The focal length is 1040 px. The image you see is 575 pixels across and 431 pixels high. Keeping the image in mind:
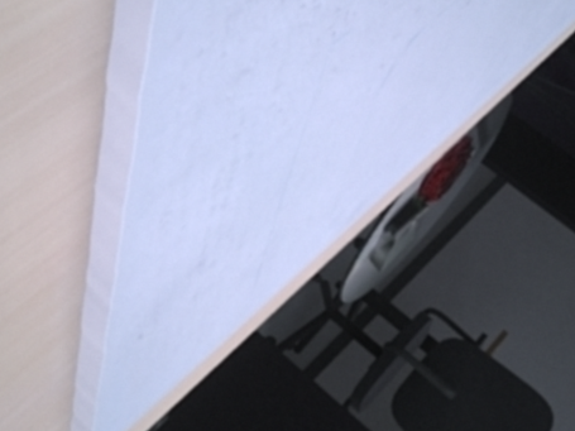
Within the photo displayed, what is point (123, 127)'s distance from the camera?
35.7 centimetres

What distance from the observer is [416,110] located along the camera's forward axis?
647mm

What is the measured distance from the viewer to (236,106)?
41.0cm

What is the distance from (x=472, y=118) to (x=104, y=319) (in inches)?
20.19

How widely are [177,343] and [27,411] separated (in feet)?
0.313

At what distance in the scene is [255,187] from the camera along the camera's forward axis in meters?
0.495

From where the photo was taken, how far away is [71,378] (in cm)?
51.5

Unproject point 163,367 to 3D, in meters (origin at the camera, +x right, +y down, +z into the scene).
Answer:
(-0.067, 0.082, 0.572)

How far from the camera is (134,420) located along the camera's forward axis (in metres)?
0.596

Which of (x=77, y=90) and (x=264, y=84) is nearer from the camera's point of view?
(x=77, y=90)

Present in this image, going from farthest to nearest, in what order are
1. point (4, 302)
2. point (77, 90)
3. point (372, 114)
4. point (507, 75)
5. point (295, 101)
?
point (507, 75), point (372, 114), point (295, 101), point (4, 302), point (77, 90)

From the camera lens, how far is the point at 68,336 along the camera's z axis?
0.475 metres

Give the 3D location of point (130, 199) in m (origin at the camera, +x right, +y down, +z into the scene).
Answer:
(-0.058, -0.006, 0.386)

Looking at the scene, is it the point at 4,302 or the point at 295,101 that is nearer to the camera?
the point at 4,302

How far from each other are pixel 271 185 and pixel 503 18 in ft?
0.804

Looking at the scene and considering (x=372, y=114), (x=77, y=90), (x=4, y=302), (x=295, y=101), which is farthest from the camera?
(x=372, y=114)

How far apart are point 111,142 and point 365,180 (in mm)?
314

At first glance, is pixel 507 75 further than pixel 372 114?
Yes

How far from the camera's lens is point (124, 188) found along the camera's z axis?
38.0 centimetres

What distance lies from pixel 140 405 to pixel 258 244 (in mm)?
114

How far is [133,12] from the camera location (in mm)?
315

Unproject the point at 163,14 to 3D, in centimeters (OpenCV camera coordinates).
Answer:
(-3.8, -6.1, 31.4)

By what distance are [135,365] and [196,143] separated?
0.170 m
